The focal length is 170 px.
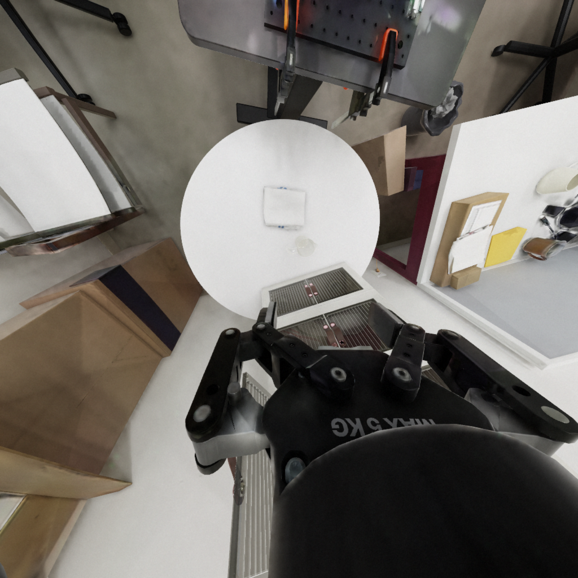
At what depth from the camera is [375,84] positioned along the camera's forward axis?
387 mm

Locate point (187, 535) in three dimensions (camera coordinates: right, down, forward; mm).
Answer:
(-293, 709, 482)

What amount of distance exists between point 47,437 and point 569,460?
150.8 cm

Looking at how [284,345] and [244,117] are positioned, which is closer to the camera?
[284,345]

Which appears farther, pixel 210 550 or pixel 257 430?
pixel 210 550

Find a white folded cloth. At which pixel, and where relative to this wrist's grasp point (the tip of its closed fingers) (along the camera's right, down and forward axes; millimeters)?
[284,208], offset (-50, -346, 513)

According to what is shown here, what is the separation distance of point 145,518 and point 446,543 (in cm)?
96.8

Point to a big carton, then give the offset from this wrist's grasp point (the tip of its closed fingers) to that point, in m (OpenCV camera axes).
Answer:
(127, 283), offset (-0.871, -0.045, 0.707)

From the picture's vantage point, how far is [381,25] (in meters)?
0.335

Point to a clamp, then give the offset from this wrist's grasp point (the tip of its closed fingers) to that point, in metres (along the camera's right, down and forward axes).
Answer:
(359, 100), offset (0.153, -0.510, 0.270)

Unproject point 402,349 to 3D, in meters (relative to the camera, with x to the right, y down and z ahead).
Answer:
(0.057, 0.030, 0.085)

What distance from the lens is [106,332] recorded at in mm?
768

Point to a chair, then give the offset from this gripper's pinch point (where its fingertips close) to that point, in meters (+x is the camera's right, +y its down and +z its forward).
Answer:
[63, 194], offset (-0.955, -0.404, 0.520)

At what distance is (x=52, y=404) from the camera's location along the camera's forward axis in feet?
1.784

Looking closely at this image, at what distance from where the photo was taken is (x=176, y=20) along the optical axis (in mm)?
838

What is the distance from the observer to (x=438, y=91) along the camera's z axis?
41.2cm

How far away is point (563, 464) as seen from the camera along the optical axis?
0.253m

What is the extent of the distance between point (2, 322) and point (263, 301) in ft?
3.614

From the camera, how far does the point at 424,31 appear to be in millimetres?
356

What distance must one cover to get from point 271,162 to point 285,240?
29.1cm

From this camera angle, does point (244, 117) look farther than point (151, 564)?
Yes
